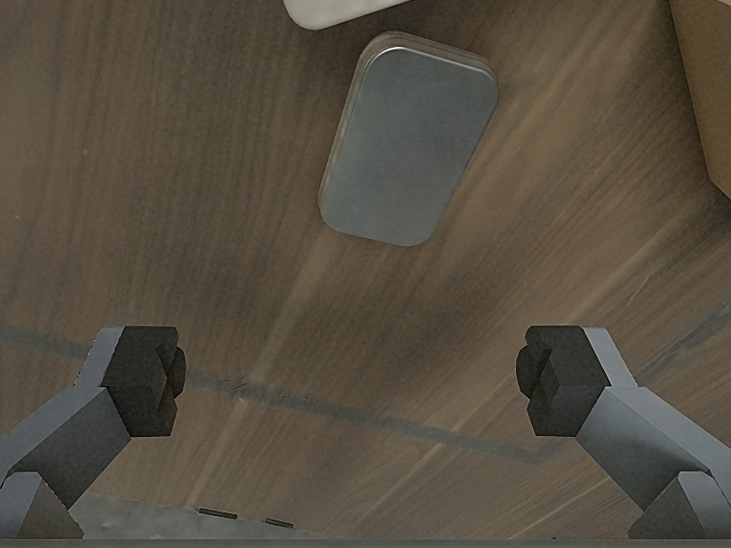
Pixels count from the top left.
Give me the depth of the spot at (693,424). approximately 92 mm
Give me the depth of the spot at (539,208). approximately 283 mm
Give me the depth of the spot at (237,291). approximately 316 mm
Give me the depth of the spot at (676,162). approximately 267 mm
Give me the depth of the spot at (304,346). approximately 353 mm
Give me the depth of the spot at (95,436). approximately 93 mm
